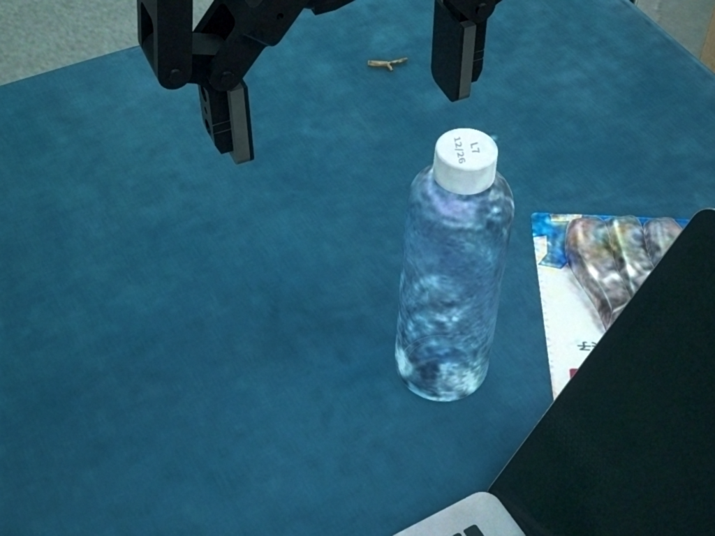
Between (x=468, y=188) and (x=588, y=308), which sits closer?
(x=468, y=188)

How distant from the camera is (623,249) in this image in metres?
0.750

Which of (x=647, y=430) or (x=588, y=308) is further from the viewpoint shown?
(x=588, y=308)

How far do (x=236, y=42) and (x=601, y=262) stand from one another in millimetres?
415

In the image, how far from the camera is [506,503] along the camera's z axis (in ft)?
2.027

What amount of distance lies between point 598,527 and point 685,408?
0.081 metres

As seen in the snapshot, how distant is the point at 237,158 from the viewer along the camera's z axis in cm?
42.3

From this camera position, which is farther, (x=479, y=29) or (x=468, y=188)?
(x=468, y=188)

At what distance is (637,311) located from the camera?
56.0cm

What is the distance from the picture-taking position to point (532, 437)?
0.606 meters

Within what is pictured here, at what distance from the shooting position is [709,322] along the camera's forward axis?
0.531 meters

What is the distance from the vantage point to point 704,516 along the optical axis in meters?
0.530

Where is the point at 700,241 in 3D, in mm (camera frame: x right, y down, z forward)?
(163, -12, 535)

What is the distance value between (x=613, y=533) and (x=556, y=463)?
4.7cm

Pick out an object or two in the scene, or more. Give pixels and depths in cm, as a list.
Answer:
- clear plastic bottle (463, 296): 60.7 cm

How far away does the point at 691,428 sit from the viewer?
1.758 feet

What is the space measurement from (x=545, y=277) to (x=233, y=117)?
1.261 feet

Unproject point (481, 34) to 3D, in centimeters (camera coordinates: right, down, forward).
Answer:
(4.8, -9.0, 43.7)
